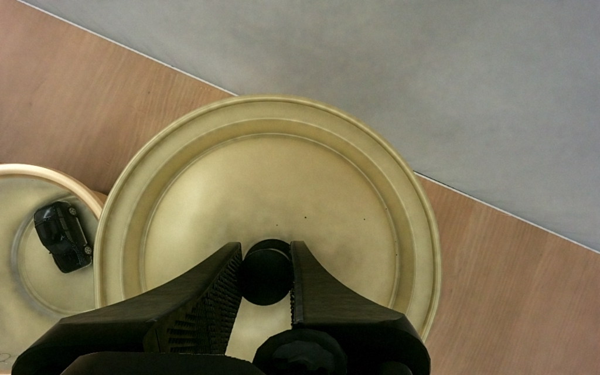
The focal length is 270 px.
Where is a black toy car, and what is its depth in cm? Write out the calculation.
Position in the image: (64, 229)
Opposite edges: (49, 203), (75, 270)
Apparent size = sqrt((75 - 49)^2 + (270 - 203)^2) = 72 px
Real size: about 6.7 cm
Distance from the camera = focal length * real size / apparent size = 270 * 6.7 / 72 = 25.1 cm
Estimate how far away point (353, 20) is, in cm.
11.4
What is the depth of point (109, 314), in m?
0.05
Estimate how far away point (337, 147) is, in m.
0.14
